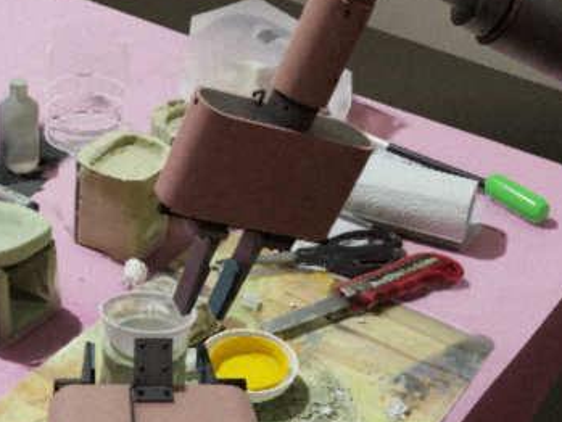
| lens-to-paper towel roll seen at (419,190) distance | 1.261 m |
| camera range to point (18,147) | 1.294 m |
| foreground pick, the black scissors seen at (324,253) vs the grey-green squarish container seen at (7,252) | The grey-green squarish container |
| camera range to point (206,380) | 0.933 m |
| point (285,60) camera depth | 0.882 m |
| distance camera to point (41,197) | 1.276 m |
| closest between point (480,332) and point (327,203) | Point (327,203) |
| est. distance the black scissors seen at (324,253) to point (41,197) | 0.295 m |
